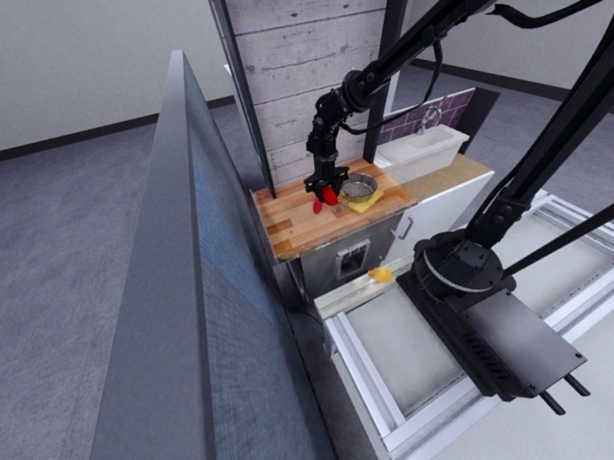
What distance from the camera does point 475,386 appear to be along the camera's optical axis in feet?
0.890

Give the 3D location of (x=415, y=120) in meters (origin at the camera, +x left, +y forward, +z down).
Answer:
(-0.387, 0.669, -0.393)

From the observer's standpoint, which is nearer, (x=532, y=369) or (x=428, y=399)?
(x=532, y=369)

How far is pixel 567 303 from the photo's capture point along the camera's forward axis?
325 mm

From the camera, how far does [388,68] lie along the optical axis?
0.642ft

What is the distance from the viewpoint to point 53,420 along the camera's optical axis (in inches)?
28.53

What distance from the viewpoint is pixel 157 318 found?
0.429 feet

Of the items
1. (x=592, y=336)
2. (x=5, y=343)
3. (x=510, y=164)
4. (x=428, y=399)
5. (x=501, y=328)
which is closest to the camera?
(x=501, y=328)

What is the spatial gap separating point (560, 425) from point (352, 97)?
0.540m

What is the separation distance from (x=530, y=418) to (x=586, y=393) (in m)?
0.118

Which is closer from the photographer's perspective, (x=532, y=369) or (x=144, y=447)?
(x=144, y=447)

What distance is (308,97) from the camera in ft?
1.450

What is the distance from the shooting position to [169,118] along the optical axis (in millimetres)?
373

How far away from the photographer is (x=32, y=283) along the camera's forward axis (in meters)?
1.130

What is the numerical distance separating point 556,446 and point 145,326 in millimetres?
524

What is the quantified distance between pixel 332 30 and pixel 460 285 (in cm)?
51.1

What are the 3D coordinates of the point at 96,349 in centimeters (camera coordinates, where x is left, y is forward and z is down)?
(97.7, 86.8, 55.5)
